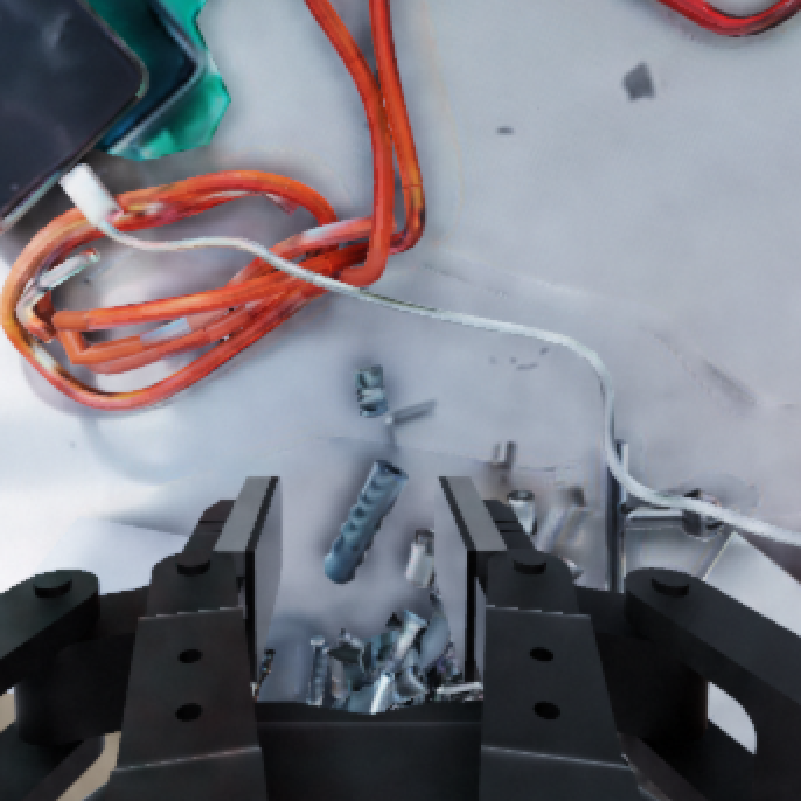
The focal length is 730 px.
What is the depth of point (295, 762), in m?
0.070
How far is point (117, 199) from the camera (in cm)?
22.3
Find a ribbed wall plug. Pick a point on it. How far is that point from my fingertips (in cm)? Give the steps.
Where the fingertips would meet: at (358, 535), depth ≈ 14.6 cm
Ribbed wall plug: at (372, 517), depth ≈ 23.6 cm
Forward = object depth − fingertip depth = 23.6 − 14.6 = 9.0 cm
Right of the fingertips ≈ 0.5 cm
Down from the fingertips ≈ 2.4 cm
Distance = √(forward² + right² + down²) = √(9.0² + 0.5² + 2.4²) = 9.3 cm
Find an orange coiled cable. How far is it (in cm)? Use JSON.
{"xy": [148, 209], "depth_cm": 22.5}
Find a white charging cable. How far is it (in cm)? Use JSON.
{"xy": [82, 190], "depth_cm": 21.9}
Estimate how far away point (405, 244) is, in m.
0.232
